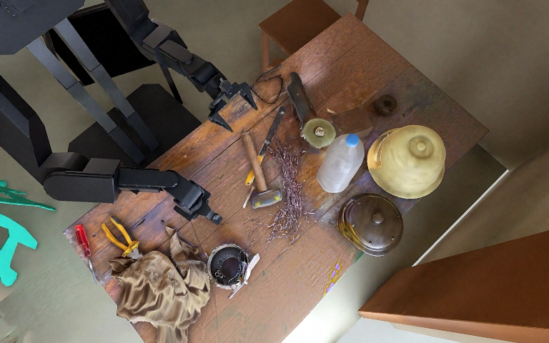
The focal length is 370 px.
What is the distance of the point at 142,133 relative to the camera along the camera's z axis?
1695 millimetres

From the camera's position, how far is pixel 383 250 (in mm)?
1122

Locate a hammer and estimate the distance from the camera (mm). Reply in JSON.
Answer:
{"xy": [255, 200], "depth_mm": 1176}

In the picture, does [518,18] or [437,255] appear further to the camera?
[437,255]

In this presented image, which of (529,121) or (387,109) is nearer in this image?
(387,109)

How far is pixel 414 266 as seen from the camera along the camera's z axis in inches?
65.33

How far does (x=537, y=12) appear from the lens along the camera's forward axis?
1436 millimetres

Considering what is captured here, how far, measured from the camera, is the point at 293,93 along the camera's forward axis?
1.28 metres

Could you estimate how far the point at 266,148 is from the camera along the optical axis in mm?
1276

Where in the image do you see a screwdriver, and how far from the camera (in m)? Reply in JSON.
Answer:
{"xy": [78, 229], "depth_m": 1.155}

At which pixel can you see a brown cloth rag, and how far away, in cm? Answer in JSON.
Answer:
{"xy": [188, 285], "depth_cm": 108.6}

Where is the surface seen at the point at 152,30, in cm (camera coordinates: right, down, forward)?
(-39.7, -46.0, 120.9)

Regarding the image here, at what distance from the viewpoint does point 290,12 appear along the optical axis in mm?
1843

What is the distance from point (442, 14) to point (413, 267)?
1.20 m

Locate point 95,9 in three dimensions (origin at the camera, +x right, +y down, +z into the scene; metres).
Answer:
(-0.930, -0.841, 1.929)

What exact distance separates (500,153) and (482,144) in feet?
0.35

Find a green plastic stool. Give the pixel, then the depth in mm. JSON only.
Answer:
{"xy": [9, 245], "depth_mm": 1792}

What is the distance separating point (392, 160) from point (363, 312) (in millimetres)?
918

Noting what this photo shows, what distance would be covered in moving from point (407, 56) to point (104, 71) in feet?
5.37

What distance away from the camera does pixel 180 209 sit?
1.09 meters
